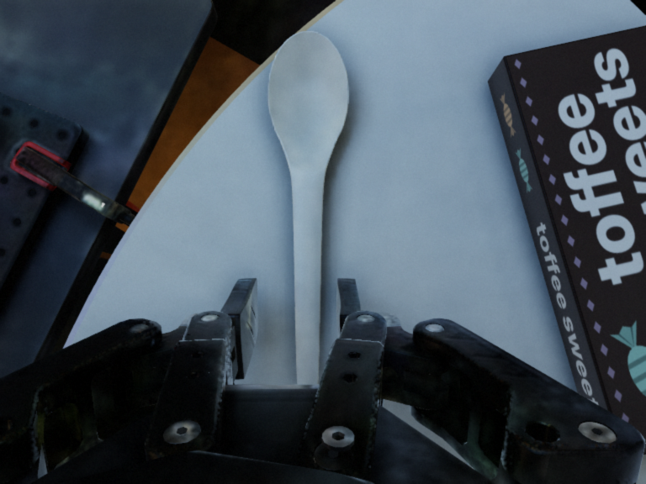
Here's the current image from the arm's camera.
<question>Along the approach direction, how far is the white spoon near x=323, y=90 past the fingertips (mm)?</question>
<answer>40 mm</answer>
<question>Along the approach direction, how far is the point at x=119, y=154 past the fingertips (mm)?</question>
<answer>218 mm</answer>
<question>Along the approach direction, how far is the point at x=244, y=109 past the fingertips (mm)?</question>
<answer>46 mm</answer>
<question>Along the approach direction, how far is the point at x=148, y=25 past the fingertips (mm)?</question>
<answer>264 mm</answer>
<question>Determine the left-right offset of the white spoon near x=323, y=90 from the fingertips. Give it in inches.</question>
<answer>right by 0.4 in</answer>
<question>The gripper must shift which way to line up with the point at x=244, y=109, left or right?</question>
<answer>left</answer>
